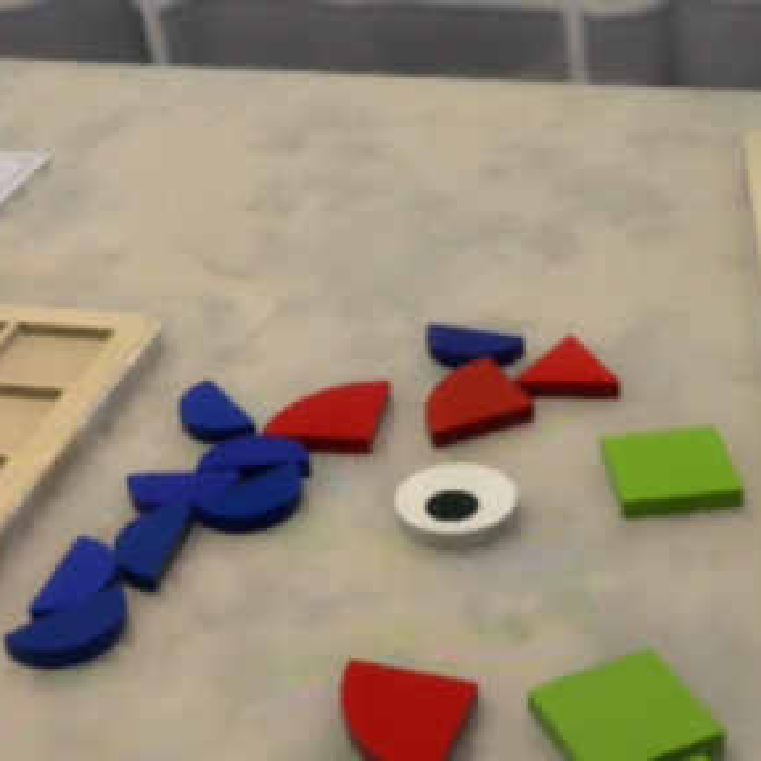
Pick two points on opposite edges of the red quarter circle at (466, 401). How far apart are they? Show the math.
True size ≈ 2.2 cm
Edge pixels: (425, 413), (517, 387)
Apparent size = √((517 − 425)² + (413 − 387)²) = 96 px
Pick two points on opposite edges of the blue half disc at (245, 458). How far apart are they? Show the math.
True size ≈ 2.3 cm
Edge pixels: (198, 462), (306, 453)
Apparent size = √((306 − 198)² + (462 − 453)²) = 108 px
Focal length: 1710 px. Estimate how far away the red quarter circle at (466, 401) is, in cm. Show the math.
Distance = focal length × true size ÷ apparent size = 1710 × 2.2 ÷ 96 = 39.2 cm
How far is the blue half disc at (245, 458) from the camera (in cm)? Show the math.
Distance = focal length × true size ÷ apparent size = 1710 × 2.3 ÷ 108 = 36.4 cm
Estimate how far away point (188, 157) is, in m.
0.530
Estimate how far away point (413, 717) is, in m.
0.295
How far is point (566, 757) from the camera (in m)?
0.289
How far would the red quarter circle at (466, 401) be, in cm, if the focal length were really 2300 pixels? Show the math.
Distance = focal length × true size ÷ apparent size = 2300 × 2.2 ÷ 96 = 52.7 cm
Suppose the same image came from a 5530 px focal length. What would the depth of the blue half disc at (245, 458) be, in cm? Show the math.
Distance = focal length × true size ÷ apparent size = 5530 × 2.3 ÷ 108 = 117.8 cm
